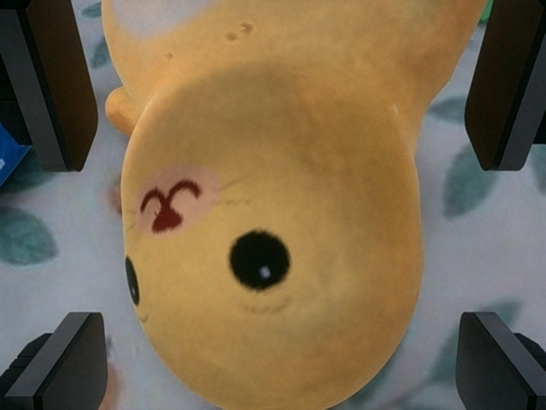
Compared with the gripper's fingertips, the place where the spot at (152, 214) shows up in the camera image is higher.
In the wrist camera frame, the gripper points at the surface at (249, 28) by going up.
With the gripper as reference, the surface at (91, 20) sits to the left.
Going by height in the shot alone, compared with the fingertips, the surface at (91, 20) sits higher.
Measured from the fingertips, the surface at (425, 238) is 3.6 inches away.
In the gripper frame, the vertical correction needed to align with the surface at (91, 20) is 3.3 inches up.
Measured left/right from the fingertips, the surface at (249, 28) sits 0.3 inches to the left.
